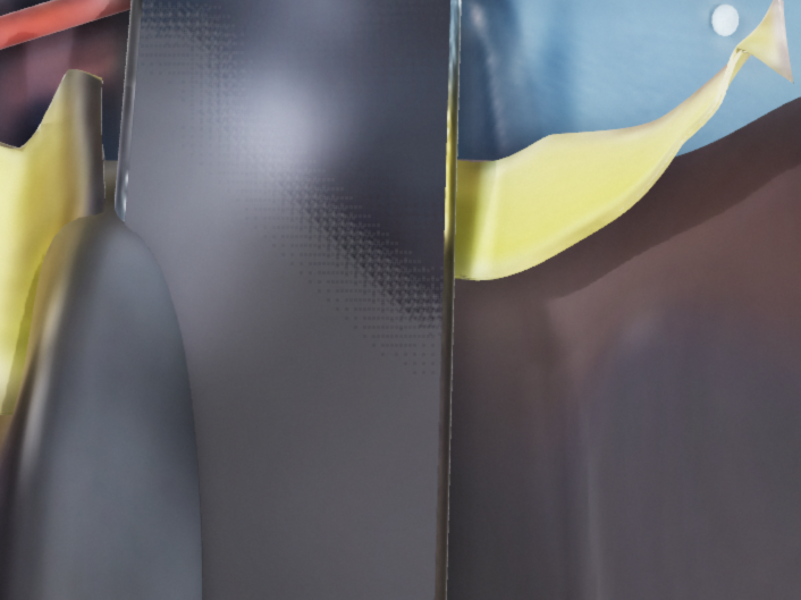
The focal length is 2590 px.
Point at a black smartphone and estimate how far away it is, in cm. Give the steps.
Location: (228, 98)
Edge pixels: (162, 273), (453, 280)
Span in pixels = √((453 - 162)² + (280 - 273)²) = 291 px
True span ≈ 5.7 cm
Depth = focal length · true span / span in pixels = 2590 · 5.7 / 291 = 50.7 cm
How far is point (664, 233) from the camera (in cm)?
51.1
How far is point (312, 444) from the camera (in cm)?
49.3
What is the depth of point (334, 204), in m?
0.51
